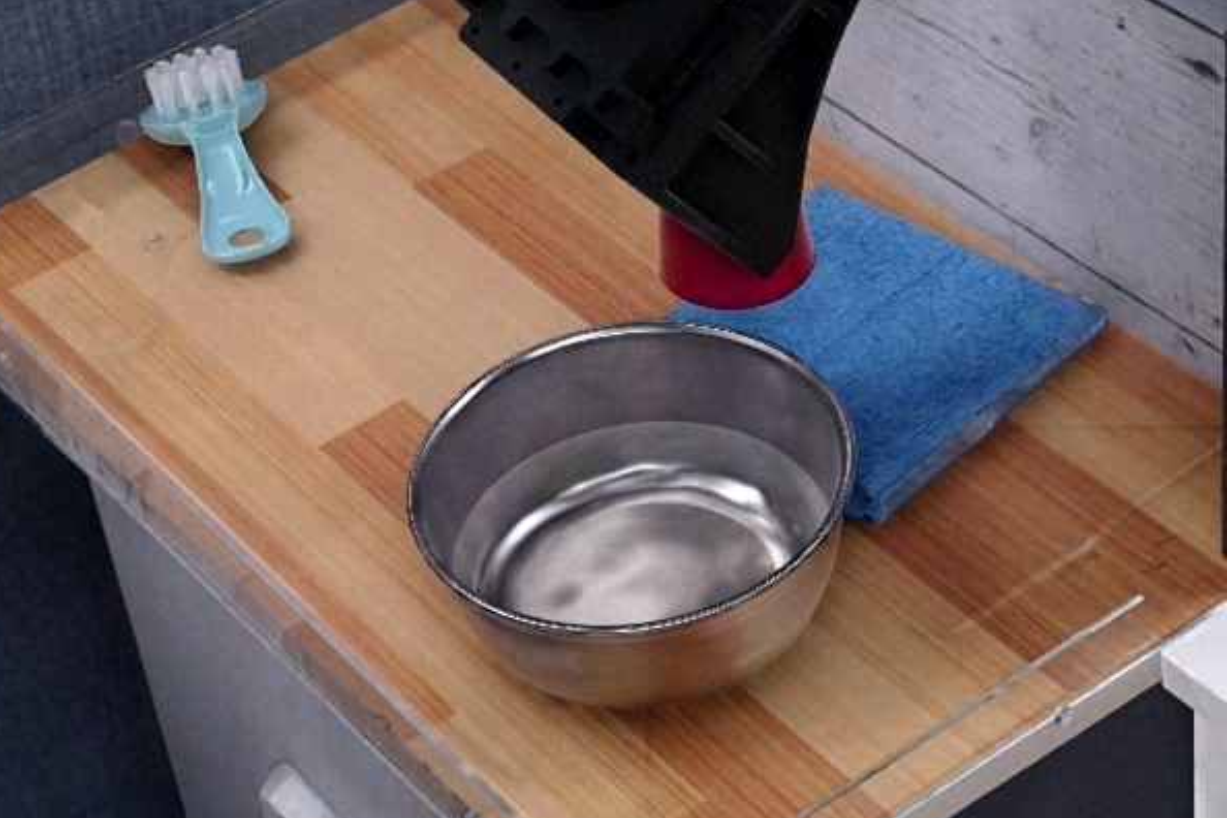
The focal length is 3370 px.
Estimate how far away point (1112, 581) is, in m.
0.873
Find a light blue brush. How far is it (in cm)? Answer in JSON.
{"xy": [186, 96], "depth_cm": 106.4}
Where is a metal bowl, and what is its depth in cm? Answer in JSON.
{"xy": [610, 589], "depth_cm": 89.4}
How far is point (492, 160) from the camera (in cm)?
105.5
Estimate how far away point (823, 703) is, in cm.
85.4
